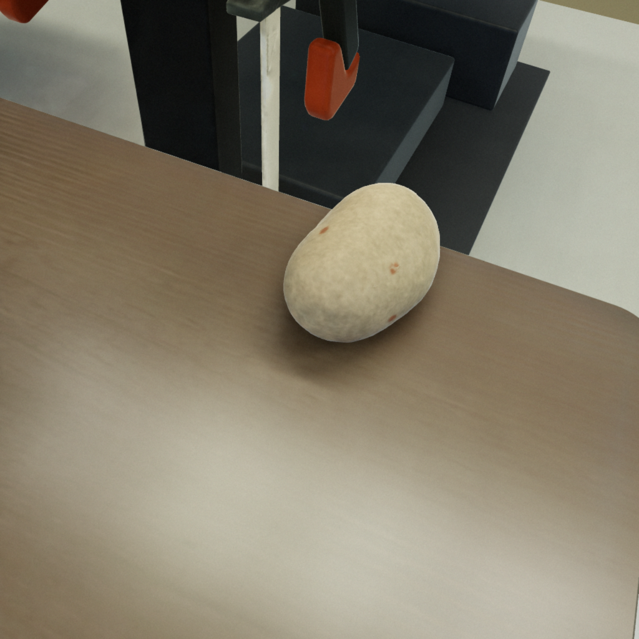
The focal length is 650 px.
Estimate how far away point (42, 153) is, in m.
0.25
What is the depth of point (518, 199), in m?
1.35
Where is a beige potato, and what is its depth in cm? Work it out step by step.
Location: (377, 222)
Opposite edges: (303, 328), (426, 204)
Apparent size = √((426 − 303)² + (328 − 204)²) = 175 px
True size ≈ 5.3 cm
Depth = focal length × true size / apparent size = 650 × 5.3 / 175 = 19.7 cm
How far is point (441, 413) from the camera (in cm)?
19.1
